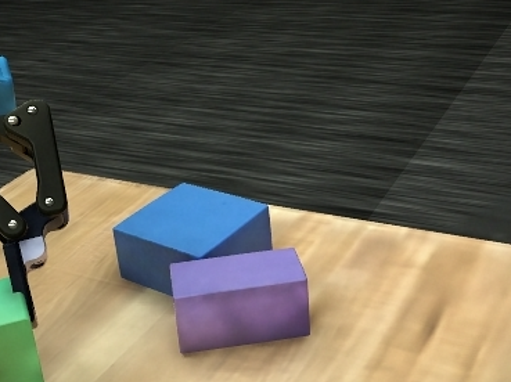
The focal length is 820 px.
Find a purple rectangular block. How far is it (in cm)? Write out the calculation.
Pixel: (266, 313)
Endpoints: (174, 309), (308, 290)
Size in the image = sqrt((308 - 174)^2 + (309 - 290)^2) = 135 px
Real size ≈ 7.6 cm
Distance from the camera = focal length * real size / size in the image = 820 * 7.6 / 135 = 46.2 cm
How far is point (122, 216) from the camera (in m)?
0.635
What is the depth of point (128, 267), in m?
0.544
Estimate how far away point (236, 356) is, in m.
0.467
